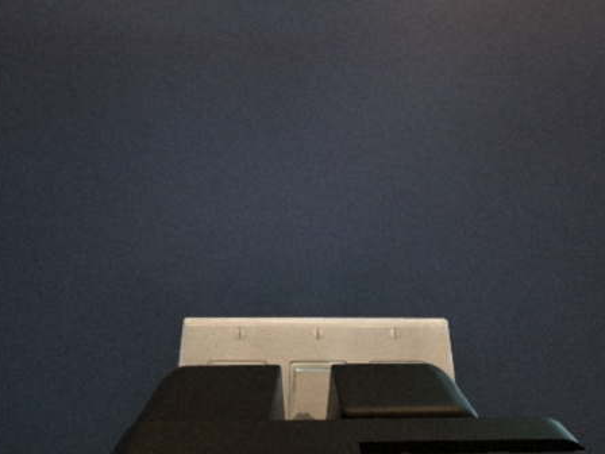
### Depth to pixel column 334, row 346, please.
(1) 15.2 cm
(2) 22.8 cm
1

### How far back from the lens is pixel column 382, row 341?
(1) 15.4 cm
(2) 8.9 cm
1

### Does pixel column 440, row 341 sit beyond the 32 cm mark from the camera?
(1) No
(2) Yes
1

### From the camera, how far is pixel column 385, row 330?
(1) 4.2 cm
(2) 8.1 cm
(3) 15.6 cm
3

